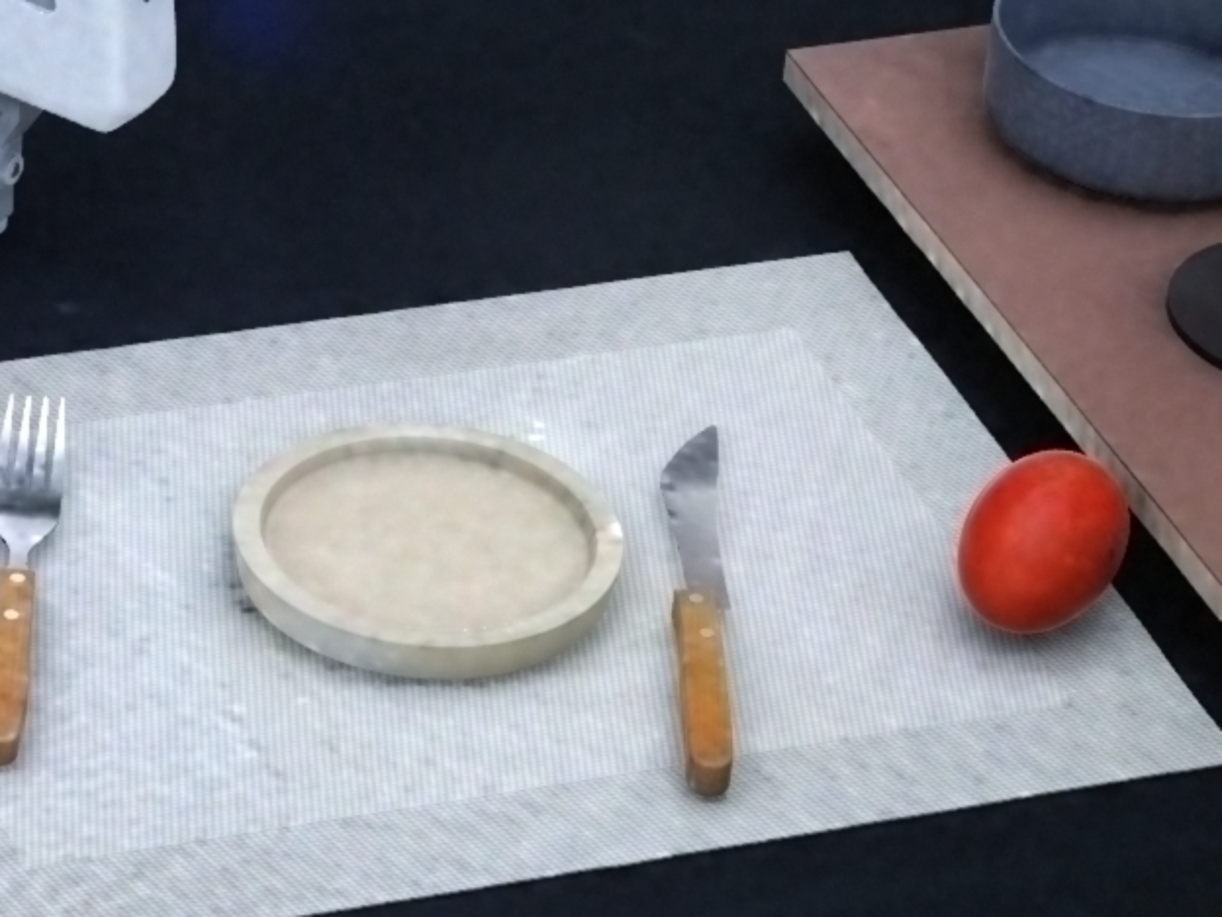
**How wide is the red tomato, so I know how far to open the claw?**
0.06 metres.

**Estimate the camera's range to the red tomato.**
1.86 metres.

**Along the viewing direction, how far away is the beige round plate at pixel (494, 522)?**
1.91 metres.

**Could you estimate how far the knife is from the camera?**
1.82 metres.

**camera to the gray pan distance pls**
2.11 metres.

